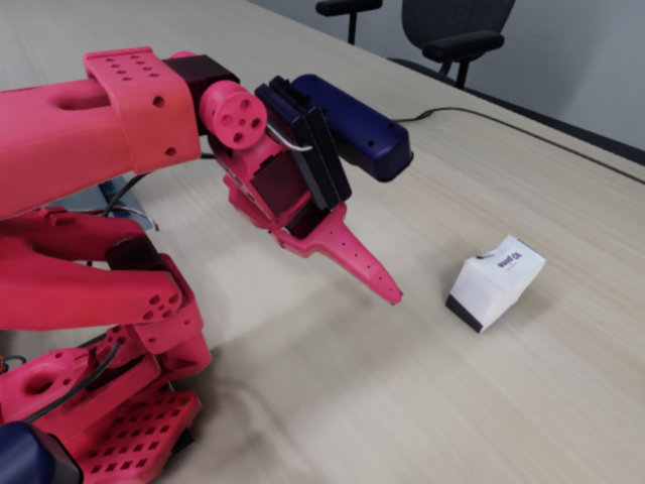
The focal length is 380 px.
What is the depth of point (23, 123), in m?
0.131
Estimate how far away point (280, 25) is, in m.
1.007
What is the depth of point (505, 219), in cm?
43.4
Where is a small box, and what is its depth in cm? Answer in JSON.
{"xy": [493, 295], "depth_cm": 29.1}
